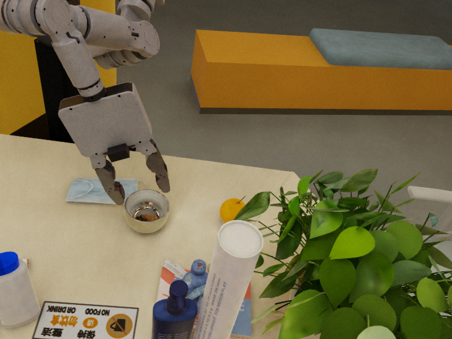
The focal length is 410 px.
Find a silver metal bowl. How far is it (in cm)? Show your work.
Position in the image: (148, 210)
Opposite edges: (124, 211), (168, 211)
Size in the image = 168 - 124 = 44 px
Actual size ≈ 10.8 cm
Depth = focal length * actual size / size in the image = 410 * 10.8 / 44 = 100.6 cm
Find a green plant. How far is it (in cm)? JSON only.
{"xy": [333, 296], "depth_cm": 66.4}
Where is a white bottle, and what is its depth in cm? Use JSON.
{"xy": [24, 306], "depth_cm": 79.8}
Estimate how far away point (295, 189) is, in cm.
126.0
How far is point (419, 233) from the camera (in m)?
0.698
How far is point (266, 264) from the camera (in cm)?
104.3
